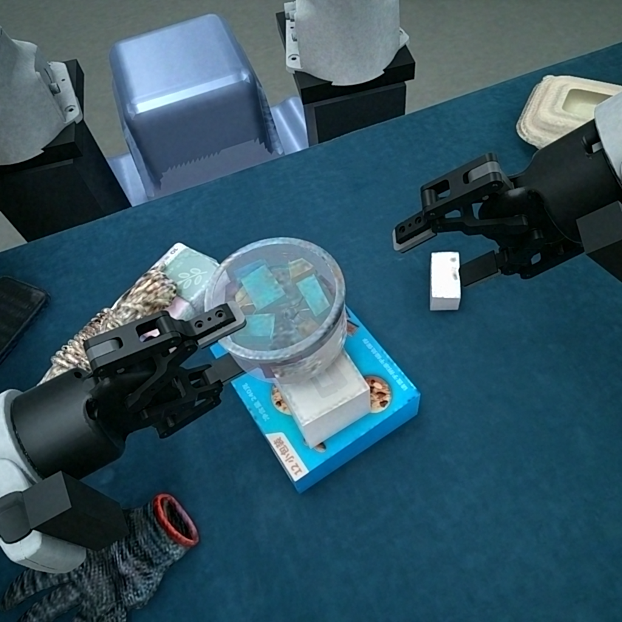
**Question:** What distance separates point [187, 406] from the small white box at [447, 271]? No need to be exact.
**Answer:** The distance is about 0.32 m.

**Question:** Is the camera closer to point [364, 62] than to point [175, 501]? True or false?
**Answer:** False

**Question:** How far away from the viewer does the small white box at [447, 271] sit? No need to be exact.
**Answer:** It's about 0.60 m away.

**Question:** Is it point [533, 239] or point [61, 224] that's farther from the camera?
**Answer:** The more distant is point [61, 224].

